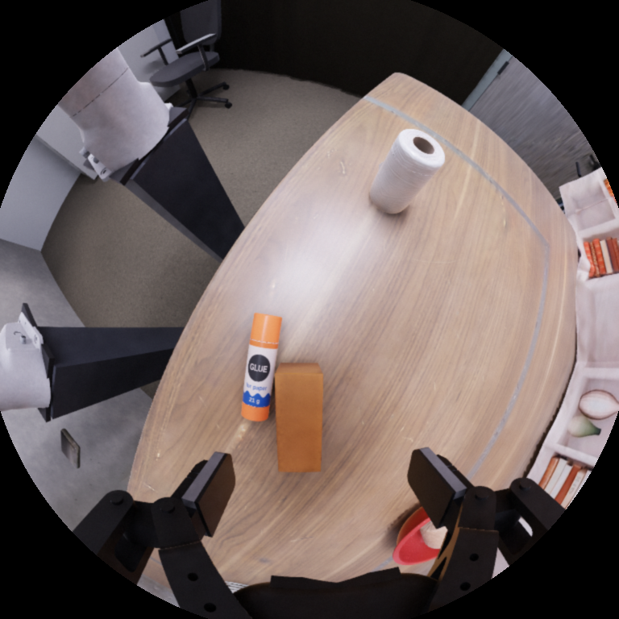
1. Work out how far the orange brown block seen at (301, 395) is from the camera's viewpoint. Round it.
0.17 metres
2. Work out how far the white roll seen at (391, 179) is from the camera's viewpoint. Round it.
0.18 metres
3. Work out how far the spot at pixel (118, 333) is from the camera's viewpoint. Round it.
0.49 metres
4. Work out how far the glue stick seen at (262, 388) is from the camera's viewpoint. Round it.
0.20 metres
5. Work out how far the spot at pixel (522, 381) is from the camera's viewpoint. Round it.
0.24 metres
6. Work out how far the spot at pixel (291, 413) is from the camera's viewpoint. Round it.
0.17 metres
